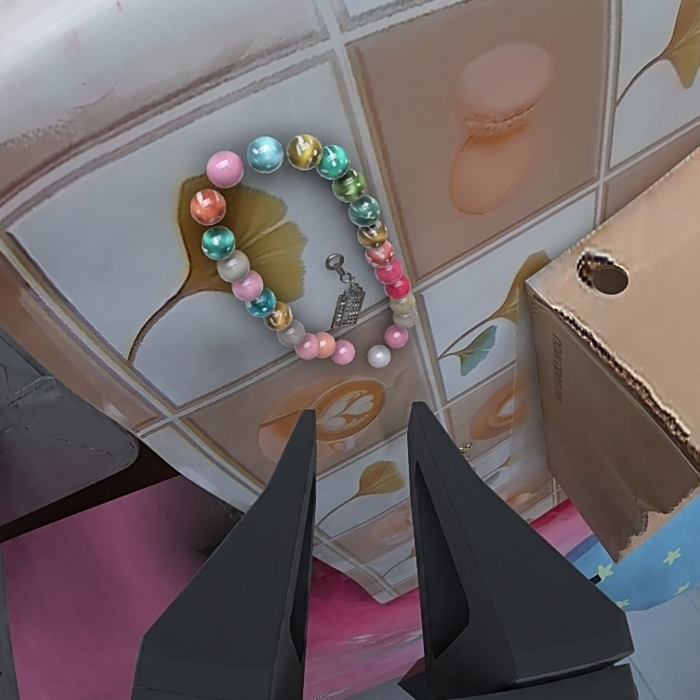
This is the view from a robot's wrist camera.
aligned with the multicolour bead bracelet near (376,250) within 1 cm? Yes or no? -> no
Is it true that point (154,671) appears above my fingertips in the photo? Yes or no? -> No.
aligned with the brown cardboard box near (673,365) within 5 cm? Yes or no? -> no
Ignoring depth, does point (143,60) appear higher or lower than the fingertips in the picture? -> In the picture, point (143,60) appears higher than the fingertips.
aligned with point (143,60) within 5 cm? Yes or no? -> no
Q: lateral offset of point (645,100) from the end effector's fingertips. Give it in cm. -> About 12.6 cm right, I think.
